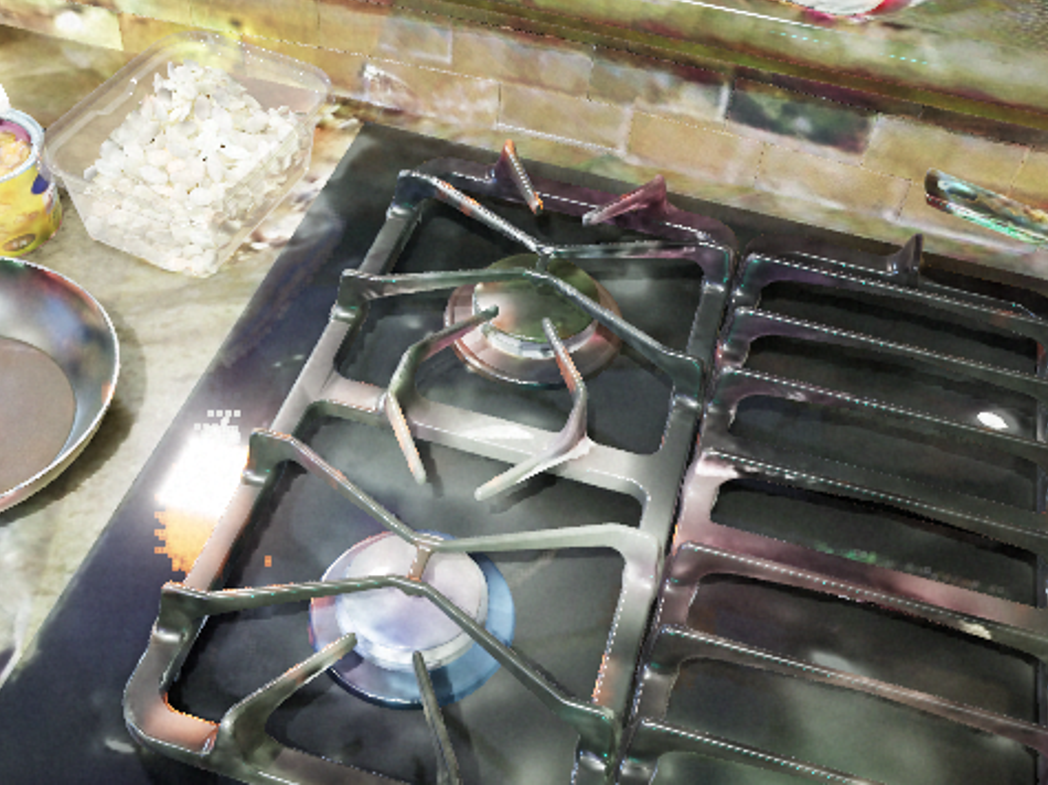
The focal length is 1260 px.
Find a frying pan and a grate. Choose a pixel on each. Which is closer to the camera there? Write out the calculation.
Frying pan: pixel (29, 364), depth ≈ 74.6 cm
Grate: pixel (155, 722), depth ≈ 57.2 cm
Depths: 57.2 < 74.6
Answer: grate
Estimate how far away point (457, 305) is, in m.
0.800
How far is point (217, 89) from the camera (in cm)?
87.6
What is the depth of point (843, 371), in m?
0.793
